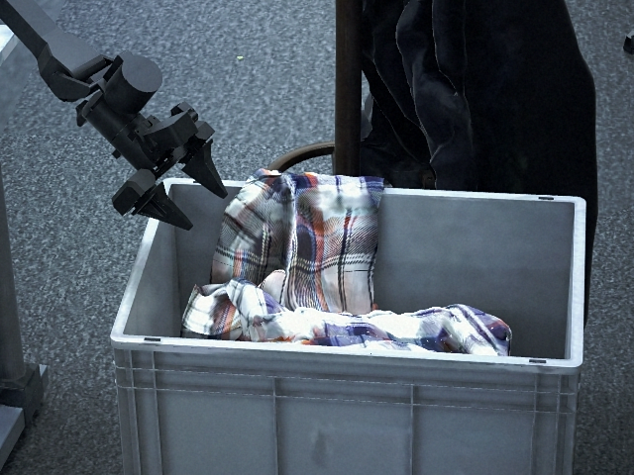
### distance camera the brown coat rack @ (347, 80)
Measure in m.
approx. 3.1 meters

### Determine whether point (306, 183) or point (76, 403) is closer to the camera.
point (306, 183)

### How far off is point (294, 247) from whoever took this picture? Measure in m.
approx. 2.9 meters

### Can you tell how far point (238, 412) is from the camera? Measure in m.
approx. 2.7 meters

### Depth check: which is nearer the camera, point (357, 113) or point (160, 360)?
point (160, 360)

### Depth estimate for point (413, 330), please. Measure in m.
approx. 2.9 meters

